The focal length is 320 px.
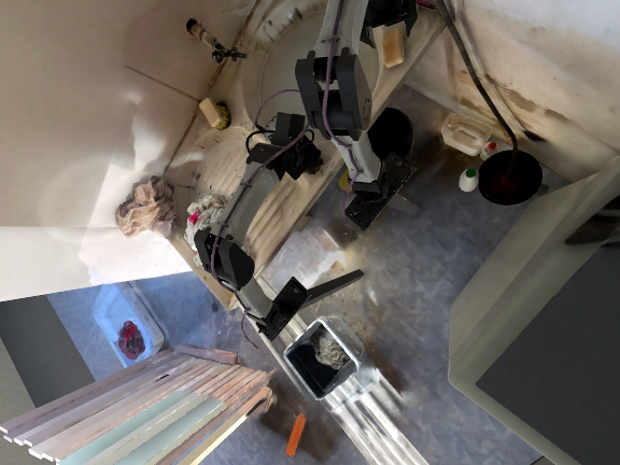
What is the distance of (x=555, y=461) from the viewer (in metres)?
0.745

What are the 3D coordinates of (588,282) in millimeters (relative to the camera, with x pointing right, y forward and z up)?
(562, 690, -102)

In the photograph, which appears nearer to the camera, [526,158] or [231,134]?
[231,134]

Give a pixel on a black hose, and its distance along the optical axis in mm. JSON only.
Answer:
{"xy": [450, 27], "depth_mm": 810}

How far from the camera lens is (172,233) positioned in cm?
119.6

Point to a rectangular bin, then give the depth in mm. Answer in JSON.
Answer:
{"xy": [313, 378], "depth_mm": 1722}

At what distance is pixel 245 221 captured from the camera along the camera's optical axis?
641 mm

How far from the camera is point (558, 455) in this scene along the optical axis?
739 mm

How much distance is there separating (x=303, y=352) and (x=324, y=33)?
1.653 m

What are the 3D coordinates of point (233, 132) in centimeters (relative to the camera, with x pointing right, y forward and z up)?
(-28.1, 112.2, 35.3)

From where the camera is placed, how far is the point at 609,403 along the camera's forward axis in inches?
27.05

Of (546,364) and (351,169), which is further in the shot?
(546,364)

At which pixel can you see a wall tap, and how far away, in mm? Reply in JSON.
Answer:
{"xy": [206, 37], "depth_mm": 864}

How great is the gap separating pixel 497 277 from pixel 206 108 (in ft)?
3.589

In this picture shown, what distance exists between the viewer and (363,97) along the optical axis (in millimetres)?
490

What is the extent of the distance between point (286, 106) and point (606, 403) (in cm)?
109.4

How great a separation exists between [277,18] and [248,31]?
0.102m

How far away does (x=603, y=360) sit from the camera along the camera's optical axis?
68.7 centimetres

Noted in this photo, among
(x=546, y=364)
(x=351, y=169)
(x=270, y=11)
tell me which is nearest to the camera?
(x=351, y=169)

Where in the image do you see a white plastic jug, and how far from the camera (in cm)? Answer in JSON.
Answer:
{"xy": [468, 141], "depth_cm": 136.5}

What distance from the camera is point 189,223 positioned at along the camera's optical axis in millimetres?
1098

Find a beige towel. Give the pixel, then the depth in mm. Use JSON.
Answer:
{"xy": [134, 214], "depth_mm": 1096}
